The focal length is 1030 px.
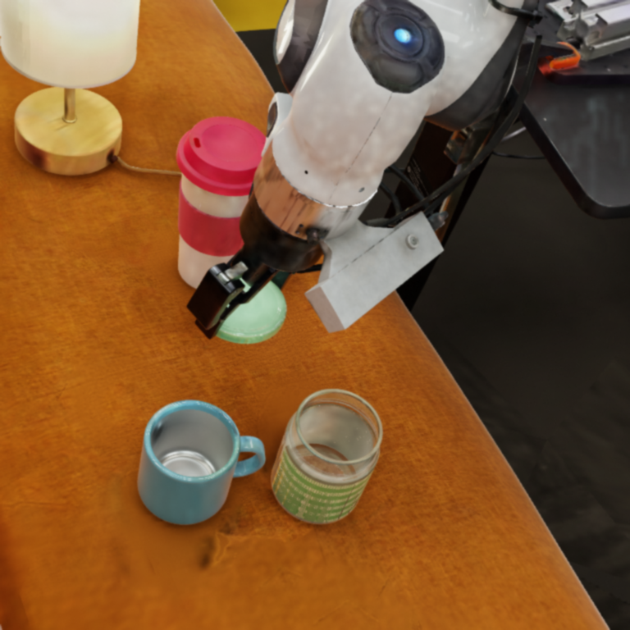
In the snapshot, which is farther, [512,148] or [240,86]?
[512,148]

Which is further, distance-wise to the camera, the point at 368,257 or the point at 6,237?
the point at 6,237

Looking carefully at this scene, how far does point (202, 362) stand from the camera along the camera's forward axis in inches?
41.00

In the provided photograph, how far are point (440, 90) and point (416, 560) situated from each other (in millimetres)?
434

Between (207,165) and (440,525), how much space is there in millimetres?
407

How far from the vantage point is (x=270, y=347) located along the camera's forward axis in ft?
3.524

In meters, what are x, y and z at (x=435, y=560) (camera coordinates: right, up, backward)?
(0.112, -0.228, -0.955)

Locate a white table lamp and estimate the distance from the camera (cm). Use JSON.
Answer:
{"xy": [45, 121], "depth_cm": 117.6}

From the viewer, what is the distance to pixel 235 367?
1047 mm

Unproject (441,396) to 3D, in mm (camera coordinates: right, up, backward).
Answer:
(137, -88, -1115)

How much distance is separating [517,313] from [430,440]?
2.787 ft

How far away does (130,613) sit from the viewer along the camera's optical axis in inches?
34.05

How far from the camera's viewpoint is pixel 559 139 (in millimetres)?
913

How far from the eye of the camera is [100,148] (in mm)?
1166

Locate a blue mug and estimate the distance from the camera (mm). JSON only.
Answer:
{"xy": [194, 486], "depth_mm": 866}

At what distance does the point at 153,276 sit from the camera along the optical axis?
1.103m

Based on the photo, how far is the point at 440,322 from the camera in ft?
5.870

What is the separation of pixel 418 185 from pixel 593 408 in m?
0.673

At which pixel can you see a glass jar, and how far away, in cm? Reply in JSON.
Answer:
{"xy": [313, 478], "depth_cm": 89.0}
